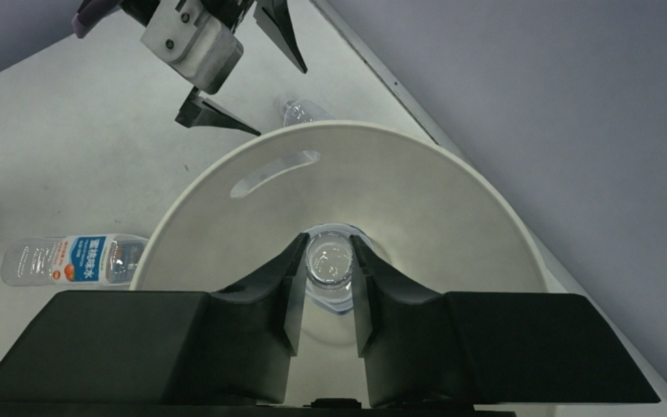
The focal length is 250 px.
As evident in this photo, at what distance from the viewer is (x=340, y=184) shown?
0.205m

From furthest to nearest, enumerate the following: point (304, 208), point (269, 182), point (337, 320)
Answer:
point (337, 320)
point (304, 208)
point (269, 182)

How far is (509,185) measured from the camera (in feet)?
1.181

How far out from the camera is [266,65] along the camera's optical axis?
44.5cm

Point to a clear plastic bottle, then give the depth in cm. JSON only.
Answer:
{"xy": [99, 268], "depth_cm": 30.1}

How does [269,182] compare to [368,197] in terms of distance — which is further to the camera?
[368,197]

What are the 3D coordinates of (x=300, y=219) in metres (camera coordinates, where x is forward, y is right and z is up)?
(0.270, -0.036, -0.013)

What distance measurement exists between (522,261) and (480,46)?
274 mm

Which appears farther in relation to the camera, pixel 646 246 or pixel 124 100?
pixel 124 100

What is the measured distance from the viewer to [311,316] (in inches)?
13.15

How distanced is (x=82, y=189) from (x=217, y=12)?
42.8cm

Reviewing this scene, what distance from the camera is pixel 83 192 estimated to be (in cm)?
39.8

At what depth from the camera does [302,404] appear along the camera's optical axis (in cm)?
19.0

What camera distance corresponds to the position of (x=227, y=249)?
0.600ft

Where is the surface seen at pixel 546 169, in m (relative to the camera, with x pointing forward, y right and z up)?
(0.295, 0.256, 0.047)

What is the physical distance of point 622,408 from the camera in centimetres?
29.9

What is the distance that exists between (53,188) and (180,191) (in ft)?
0.703

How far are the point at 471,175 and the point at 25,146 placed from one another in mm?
677
